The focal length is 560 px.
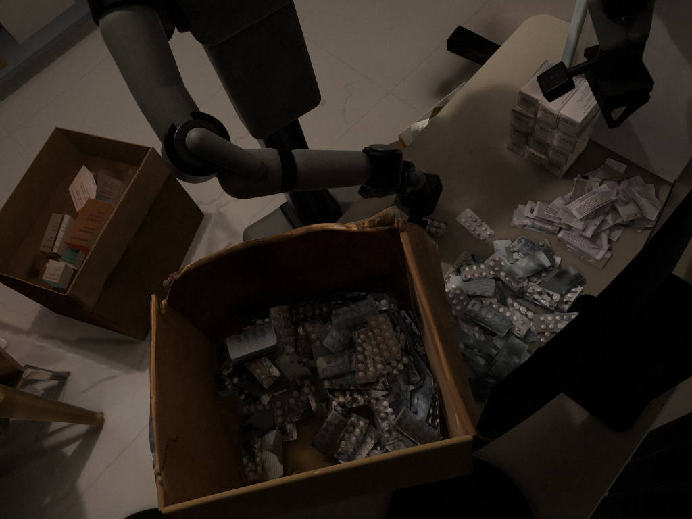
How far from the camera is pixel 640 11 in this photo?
73.1 centimetres

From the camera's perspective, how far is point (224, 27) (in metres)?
0.880

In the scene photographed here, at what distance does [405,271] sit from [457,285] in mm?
186

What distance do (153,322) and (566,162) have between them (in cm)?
79.1

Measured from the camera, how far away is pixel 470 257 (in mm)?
1064

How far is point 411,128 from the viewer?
194.1 cm

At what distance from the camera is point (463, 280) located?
1044mm

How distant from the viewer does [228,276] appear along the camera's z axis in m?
0.853

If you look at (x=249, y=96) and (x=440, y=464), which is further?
(x=249, y=96)

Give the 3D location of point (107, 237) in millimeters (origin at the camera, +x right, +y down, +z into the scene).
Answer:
(-708, -65, 1666)

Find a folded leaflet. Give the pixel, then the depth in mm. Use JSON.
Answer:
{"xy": [596, 199], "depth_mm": 1040}

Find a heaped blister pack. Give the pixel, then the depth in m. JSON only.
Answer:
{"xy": [497, 326], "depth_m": 0.985}

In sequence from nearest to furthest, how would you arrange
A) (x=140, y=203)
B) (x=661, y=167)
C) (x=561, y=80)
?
1. (x=561, y=80)
2. (x=661, y=167)
3. (x=140, y=203)

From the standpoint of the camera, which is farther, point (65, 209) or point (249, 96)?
point (65, 209)

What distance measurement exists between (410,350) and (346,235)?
0.247m

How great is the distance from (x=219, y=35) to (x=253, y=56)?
0.110m

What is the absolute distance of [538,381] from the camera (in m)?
0.610

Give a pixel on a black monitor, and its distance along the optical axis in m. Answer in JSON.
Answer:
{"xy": [623, 334], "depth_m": 0.729}

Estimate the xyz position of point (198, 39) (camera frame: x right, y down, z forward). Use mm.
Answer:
(-234, -349, 891)

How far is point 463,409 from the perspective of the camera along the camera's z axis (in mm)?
663
